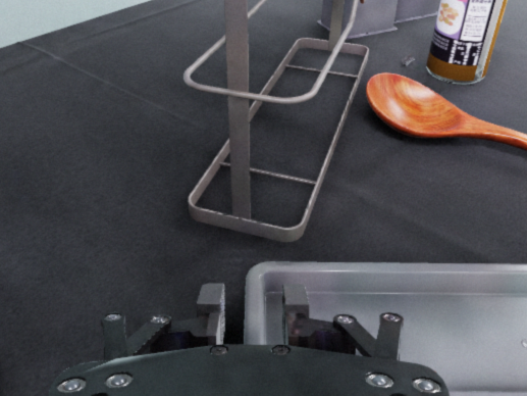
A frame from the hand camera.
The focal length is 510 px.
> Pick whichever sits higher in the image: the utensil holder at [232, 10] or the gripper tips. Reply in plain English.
The utensil holder at [232, 10] is higher in the image.
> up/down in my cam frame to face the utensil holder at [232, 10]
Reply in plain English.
As shown by the wrist cam, the gripper reaches the utensil holder in aim by moving up.
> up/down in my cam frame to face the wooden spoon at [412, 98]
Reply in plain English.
As shown by the wrist cam, the gripper reaches the wooden spoon in aim by moving up.
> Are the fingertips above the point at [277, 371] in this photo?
Yes.
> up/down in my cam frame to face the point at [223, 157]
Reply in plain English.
As shown by the wrist cam, the gripper reaches the point at [223, 157] in aim by moving up.
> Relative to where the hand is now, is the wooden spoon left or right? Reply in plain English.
In the photo, the wooden spoon is found to the right of the gripper.
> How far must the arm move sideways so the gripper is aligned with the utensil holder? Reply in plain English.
Lining my fingers up with the utensil holder takes a sideways move of 0.3 inches to the left.
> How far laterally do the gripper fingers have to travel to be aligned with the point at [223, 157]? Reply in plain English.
Lining my fingers up with the point at [223, 157] takes a sideways move of 0.7 inches to the left.
